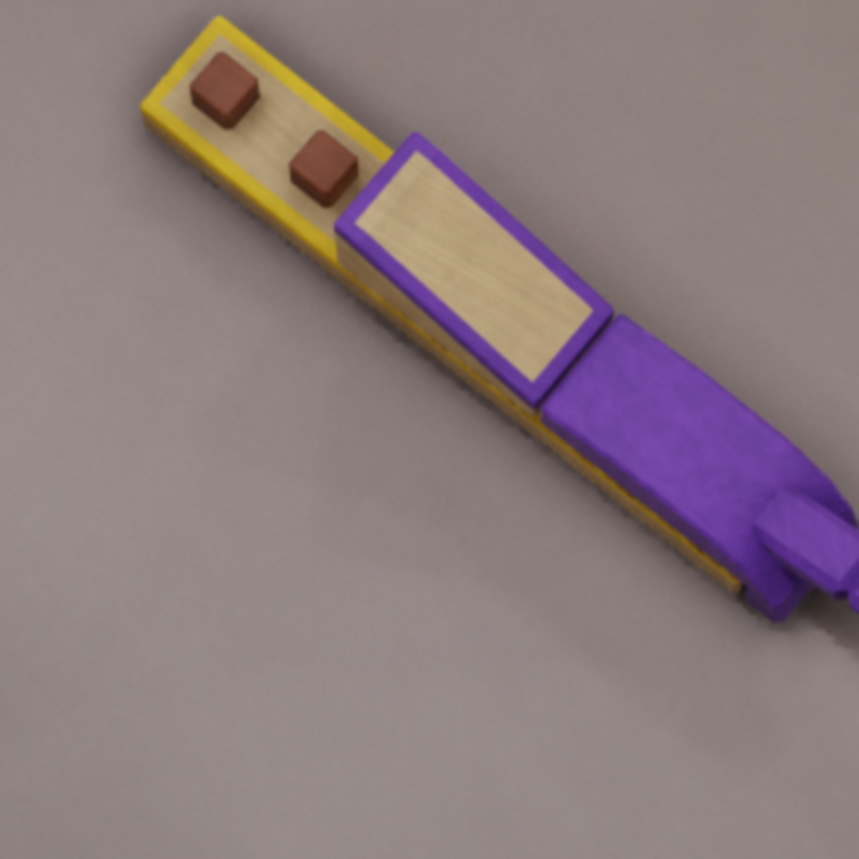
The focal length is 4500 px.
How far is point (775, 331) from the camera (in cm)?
112.2
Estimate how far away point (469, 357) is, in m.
1.095
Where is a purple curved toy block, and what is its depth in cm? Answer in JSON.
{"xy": [793, 529], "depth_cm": 107.6}
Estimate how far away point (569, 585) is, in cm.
111.0
